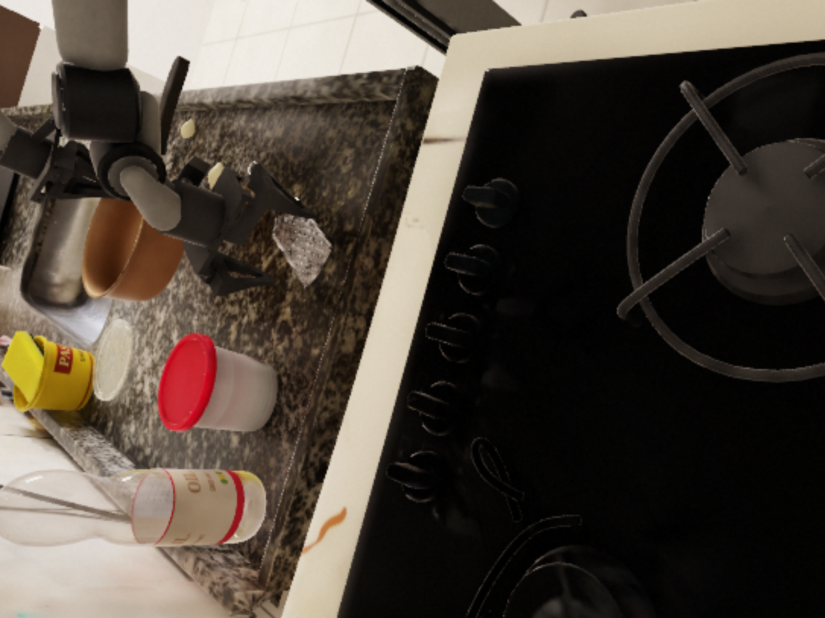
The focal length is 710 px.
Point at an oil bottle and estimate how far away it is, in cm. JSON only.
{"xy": [225, 515], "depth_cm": 74.5}
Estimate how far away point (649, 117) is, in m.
0.486
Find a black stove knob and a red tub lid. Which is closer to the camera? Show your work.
Black stove knob: at (427, 474), depth ≈ 53.2 cm
Red tub lid: at (177, 397), depth ≈ 78.7 cm
Depths: 53.2 < 78.7
Closer to the camera: black stove knob
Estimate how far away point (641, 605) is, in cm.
41.2
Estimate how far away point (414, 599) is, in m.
0.540
